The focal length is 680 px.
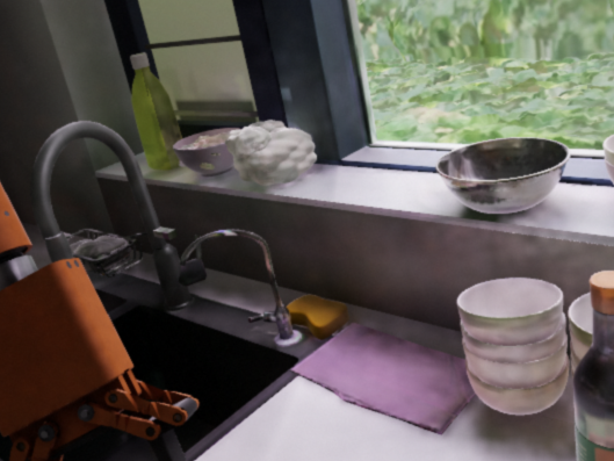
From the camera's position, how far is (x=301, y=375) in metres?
0.919

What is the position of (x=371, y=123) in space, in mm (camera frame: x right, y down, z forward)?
(115, -189, 1193)

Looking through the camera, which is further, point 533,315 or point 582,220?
point 582,220

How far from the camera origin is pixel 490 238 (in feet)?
2.782

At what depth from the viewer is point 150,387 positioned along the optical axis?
449 mm

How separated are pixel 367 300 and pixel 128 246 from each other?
0.412m

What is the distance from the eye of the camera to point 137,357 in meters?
1.235

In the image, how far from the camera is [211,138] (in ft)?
4.067

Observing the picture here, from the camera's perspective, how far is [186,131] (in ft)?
4.637

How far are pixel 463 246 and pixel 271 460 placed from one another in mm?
358

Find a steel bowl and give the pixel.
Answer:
[491, 172]

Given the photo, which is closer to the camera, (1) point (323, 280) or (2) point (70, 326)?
(2) point (70, 326)

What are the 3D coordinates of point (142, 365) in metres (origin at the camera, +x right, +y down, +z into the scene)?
(-0.299, 0.245, 1.244)

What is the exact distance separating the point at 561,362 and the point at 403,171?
43.7 cm

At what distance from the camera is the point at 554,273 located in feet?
2.647

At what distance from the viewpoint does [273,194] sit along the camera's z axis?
1094mm

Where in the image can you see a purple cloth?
(385,372)

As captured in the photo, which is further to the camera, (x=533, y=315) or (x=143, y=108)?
(x=143, y=108)

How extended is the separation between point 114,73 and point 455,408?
3.435 feet
